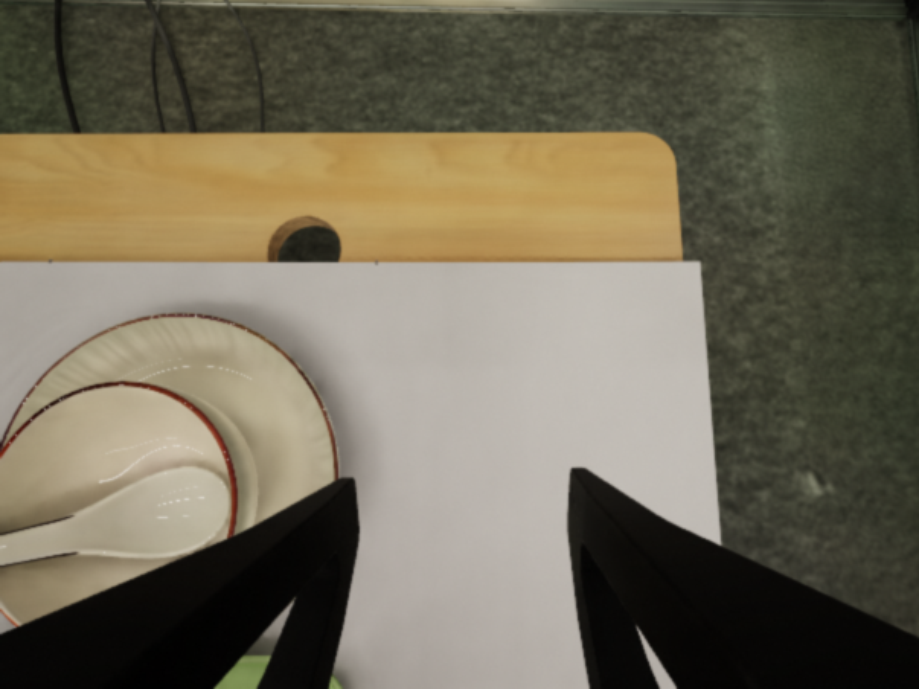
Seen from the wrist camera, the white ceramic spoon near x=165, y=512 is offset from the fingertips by 16.3 centimeters left.
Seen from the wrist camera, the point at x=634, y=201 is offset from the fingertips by 10.3 centimeters right.
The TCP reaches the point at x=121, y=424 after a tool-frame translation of 18.7 centimeters left, 7.7 centimeters down and 16.8 centimeters forward.
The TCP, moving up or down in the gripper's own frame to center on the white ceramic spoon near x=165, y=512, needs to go 12.0 centimeters down.
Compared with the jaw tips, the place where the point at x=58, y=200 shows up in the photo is higher.
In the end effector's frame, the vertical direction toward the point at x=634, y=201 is up.
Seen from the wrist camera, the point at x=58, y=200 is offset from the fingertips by 28.4 centimeters left.
